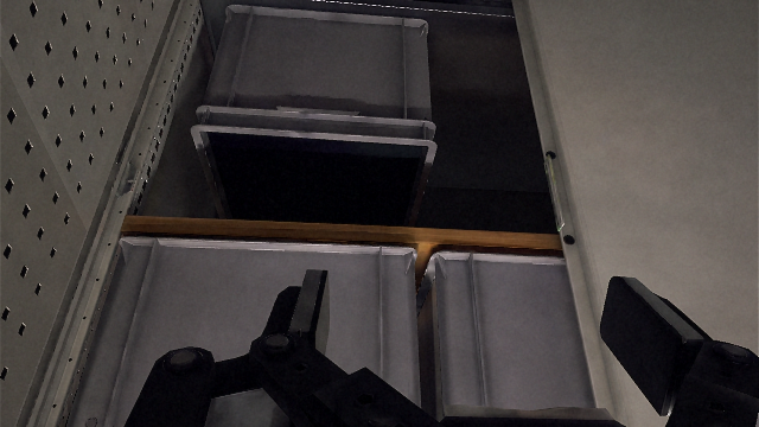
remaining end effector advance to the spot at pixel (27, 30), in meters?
about 0.261 m

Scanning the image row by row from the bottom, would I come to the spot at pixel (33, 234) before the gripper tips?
no

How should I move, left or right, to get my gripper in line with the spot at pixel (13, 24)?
left

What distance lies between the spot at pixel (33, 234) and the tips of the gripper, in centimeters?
about 42.7 cm

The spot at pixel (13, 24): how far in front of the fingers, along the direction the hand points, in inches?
about 9.5 in

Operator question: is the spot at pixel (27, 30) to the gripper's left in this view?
yes

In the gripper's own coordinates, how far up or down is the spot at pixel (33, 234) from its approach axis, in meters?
0.085 m down

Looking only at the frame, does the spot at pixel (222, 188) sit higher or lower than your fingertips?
higher

